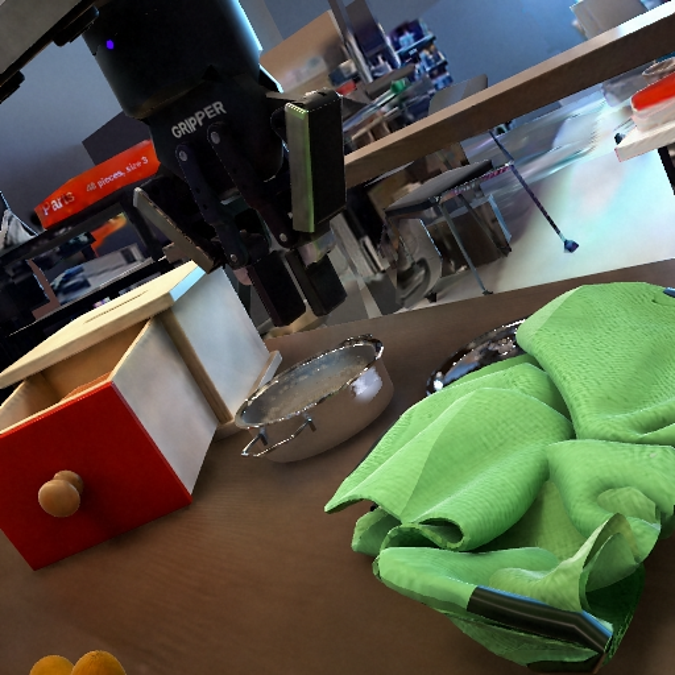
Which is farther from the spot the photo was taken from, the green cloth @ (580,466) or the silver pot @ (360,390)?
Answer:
the silver pot
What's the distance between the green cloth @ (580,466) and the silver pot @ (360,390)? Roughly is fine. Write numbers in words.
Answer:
twenty-two centimetres
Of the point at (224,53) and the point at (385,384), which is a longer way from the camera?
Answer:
the point at (385,384)
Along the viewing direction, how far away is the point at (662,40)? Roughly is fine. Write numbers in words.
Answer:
thirty-four centimetres
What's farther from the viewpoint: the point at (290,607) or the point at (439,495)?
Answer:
the point at (290,607)
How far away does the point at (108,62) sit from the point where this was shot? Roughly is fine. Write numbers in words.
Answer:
thirty-six centimetres
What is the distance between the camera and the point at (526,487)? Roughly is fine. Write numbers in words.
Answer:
twenty-three centimetres
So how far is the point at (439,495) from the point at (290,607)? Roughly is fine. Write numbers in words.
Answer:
ten centimetres
